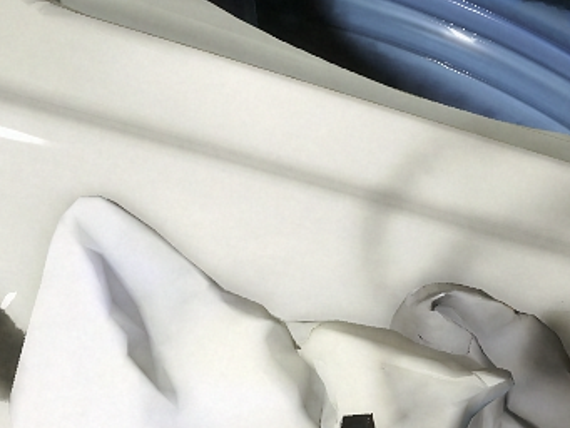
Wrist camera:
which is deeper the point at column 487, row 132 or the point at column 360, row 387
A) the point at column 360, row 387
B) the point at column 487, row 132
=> B) the point at column 487, row 132
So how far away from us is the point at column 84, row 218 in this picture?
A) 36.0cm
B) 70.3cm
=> A) 36.0cm
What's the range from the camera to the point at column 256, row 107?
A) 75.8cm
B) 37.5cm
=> B) 37.5cm
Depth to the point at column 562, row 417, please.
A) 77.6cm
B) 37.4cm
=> B) 37.4cm
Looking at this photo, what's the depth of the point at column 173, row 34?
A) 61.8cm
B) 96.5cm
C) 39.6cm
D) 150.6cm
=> C) 39.6cm
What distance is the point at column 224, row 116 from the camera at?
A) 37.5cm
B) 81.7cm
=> A) 37.5cm
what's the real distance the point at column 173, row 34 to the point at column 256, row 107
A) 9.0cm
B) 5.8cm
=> B) 5.8cm
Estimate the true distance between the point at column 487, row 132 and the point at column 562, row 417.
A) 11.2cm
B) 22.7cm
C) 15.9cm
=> C) 15.9cm
